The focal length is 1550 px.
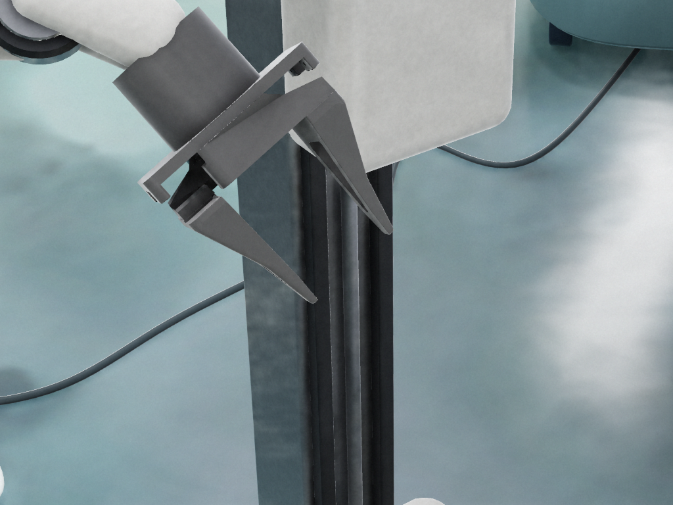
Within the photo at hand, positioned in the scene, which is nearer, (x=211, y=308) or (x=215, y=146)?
(x=215, y=146)

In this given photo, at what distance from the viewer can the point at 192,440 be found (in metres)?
2.237

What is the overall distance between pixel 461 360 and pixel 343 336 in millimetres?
994

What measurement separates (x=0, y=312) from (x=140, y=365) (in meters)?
0.286

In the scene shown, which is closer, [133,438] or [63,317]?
[133,438]

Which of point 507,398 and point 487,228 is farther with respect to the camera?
point 487,228

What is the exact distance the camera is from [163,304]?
2.527 m

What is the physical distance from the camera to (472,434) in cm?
223.2

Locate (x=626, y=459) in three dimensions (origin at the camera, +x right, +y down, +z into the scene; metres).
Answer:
(0.406, 0.291, 2.179)

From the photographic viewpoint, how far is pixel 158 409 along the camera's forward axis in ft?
7.541

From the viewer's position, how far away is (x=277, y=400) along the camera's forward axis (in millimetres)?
1464

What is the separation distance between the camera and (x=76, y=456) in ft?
7.261

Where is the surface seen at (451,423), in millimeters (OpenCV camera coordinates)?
(166, 248, 2254)

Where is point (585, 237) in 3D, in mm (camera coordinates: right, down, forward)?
(428, -25, 2667)

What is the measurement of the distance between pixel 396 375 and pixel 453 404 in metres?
0.109

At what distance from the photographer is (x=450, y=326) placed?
8.062 feet

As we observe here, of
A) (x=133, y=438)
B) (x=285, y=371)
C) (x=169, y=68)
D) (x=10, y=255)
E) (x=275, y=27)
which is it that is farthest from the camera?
(x=10, y=255)

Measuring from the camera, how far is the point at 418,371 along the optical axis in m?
2.360

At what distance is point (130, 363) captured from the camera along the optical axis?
239.4 cm

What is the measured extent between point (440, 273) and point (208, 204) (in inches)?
72.84

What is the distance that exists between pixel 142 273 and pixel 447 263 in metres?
0.511

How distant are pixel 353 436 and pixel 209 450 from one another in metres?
0.790

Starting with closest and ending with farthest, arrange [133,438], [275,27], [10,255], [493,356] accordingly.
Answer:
[275,27], [133,438], [493,356], [10,255]
